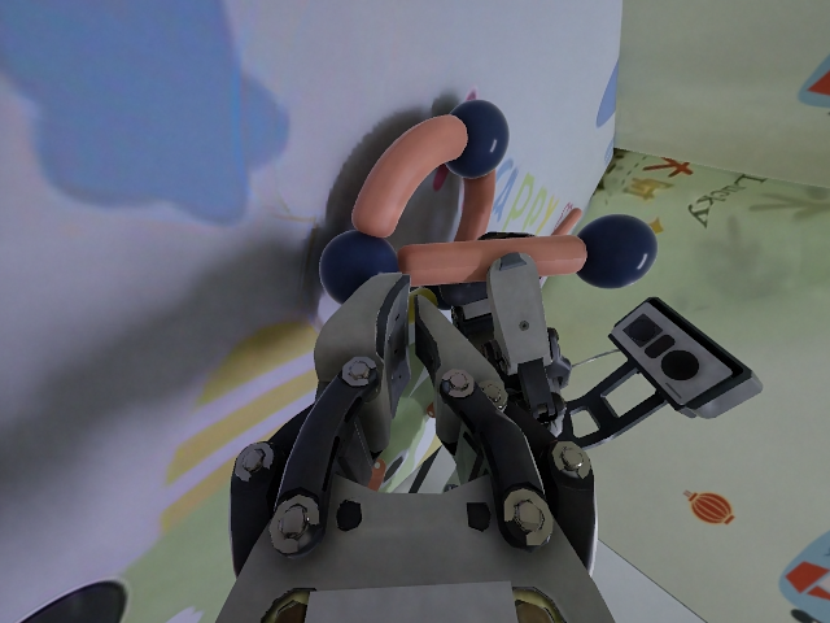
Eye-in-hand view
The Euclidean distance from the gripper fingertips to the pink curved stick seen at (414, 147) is 5.9cm.
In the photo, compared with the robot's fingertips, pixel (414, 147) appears higher.
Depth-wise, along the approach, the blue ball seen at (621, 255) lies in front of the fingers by 1.4cm.
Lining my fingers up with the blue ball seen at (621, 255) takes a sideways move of 8.9cm right.
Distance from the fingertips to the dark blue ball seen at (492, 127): 8.7cm.
